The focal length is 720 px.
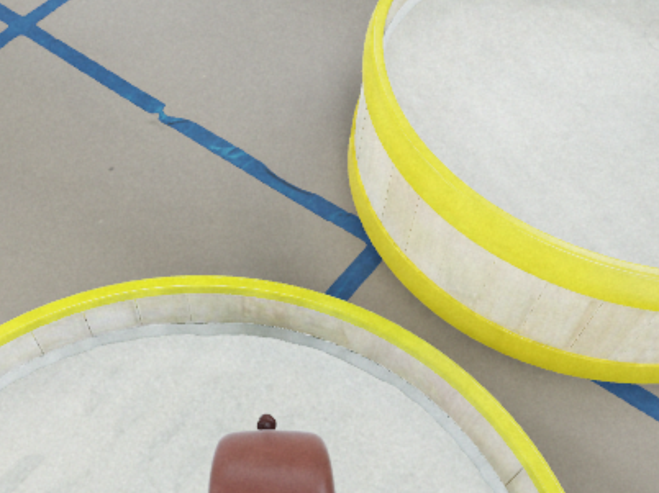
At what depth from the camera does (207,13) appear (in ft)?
1.360

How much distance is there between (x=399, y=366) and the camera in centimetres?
23.7

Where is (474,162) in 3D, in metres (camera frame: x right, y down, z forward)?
(0.061, -0.034, 0.320)

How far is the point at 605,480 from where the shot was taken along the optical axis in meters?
0.268

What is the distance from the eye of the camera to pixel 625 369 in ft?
0.931

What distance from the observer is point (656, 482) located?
269 millimetres

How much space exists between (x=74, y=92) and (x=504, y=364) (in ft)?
0.821

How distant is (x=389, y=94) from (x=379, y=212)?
0.051 meters

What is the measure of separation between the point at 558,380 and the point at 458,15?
0.620ft

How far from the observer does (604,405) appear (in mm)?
286

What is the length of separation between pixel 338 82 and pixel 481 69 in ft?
0.239

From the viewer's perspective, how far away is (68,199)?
0.332 meters

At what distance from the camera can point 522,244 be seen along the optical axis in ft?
0.825

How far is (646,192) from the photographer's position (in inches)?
12.45

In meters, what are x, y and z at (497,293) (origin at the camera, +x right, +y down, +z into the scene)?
(0.062, 0.019, 0.276)

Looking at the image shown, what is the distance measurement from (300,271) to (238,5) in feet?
0.599

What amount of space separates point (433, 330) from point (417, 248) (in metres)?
0.035

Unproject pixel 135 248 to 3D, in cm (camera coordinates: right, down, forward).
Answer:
(-8.7, 0.1, 31.7)
